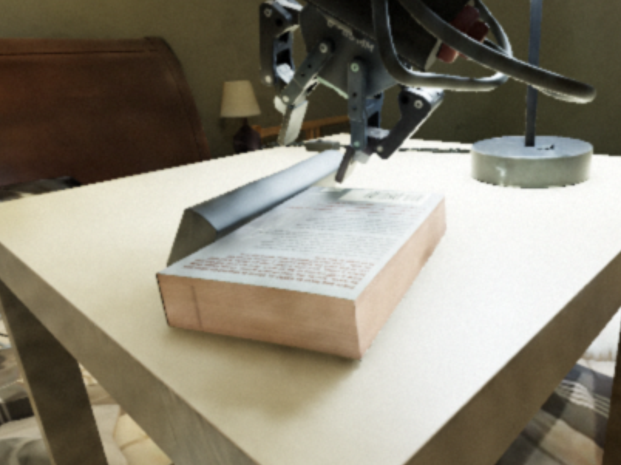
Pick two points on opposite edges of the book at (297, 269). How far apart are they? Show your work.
True size ≈ 12.8 cm
Endpoints: (177, 261), (417, 278)
Size in the image = √((417 − 177)² + (278 − 261)²) = 241 px
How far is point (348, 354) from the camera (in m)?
0.210
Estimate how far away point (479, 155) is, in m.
0.485
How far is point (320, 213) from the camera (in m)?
0.315
